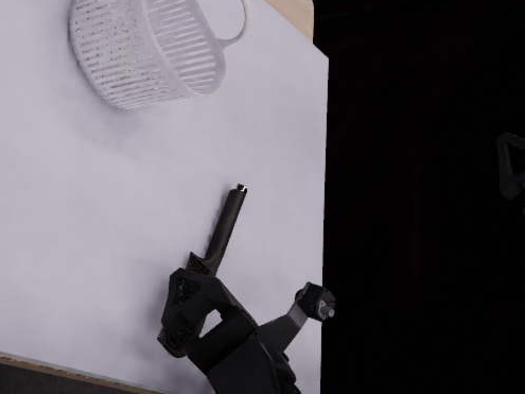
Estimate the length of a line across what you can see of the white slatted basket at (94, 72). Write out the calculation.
Actual size: about 15.9 cm
Edge pixels: (72, 39), (239, 39)
Apparent size = 239 - 72 = 167 px
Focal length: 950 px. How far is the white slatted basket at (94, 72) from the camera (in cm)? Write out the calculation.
Distance = focal length * actual size / apparent size = 950 * 15.9 / 167 = 90.4 cm
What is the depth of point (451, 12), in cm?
217.9
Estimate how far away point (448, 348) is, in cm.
186.4
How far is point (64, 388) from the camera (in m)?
1.705
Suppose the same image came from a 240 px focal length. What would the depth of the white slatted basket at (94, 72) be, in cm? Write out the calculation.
Distance = focal length * actual size / apparent size = 240 * 15.9 / 167 = 22.9 cm
